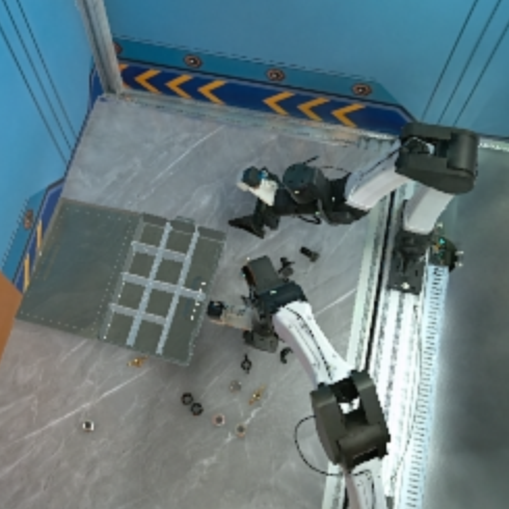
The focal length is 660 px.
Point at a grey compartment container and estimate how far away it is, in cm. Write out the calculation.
Position in the image: (75, 279)
Endpoints: (102, 342), (137, 212)
Size in the image = sqrt((137 - 102)^2 + (342 - 212)^2) = 135 px
Physical size ≈ 30.0 cm
Distance from the camera = focal length * physical size / size in the image = 660 * 30.0 / 135 = 146.7 cm
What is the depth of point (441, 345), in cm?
135.3
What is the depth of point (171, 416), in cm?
132.7
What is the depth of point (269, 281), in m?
1.184
